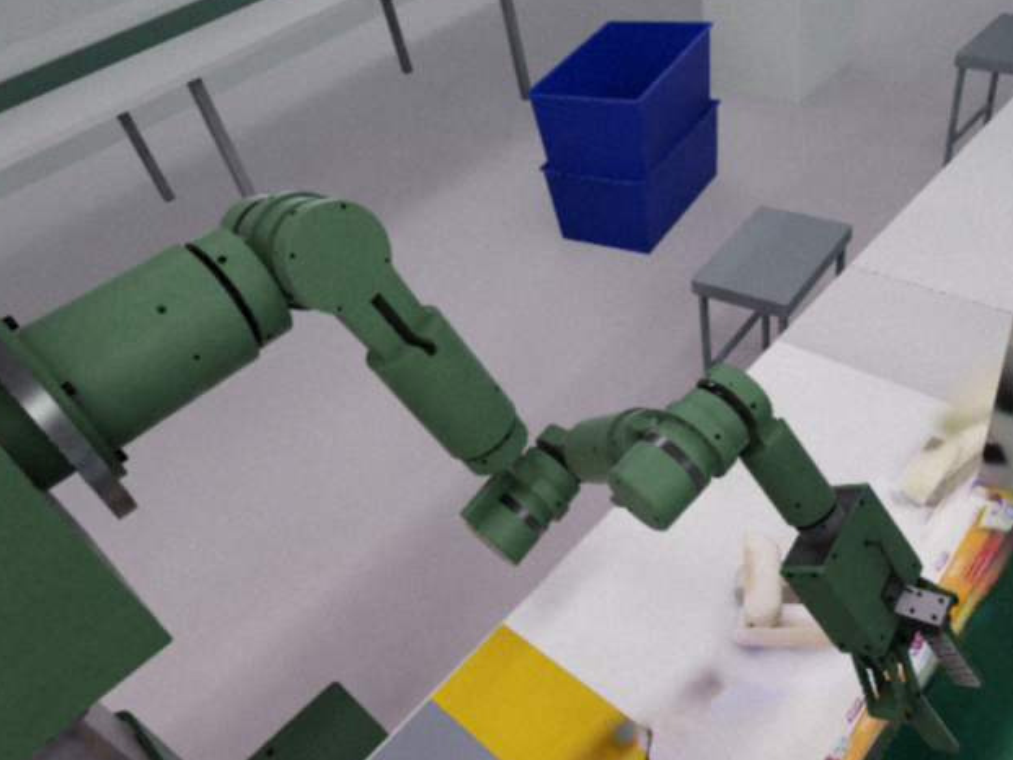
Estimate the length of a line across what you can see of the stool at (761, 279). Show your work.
Real span ≈ 40.3 cm
Edge pixels: (701, 341), (821, 218)
Span in the image = √((821 - 701)² + (341 - 218)²) = 172 px
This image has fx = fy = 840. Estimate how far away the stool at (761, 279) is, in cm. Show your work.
Depth = focal length × real span / span in the image = 840 × 40.3 / 172 = 196.8 cm
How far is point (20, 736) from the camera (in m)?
0.584
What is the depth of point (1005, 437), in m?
0.906
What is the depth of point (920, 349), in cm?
118.2
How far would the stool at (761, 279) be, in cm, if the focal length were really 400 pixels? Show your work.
Depth = focal length × real span / span in the image = 400 × 40.3 / 172 = 93.7 cm
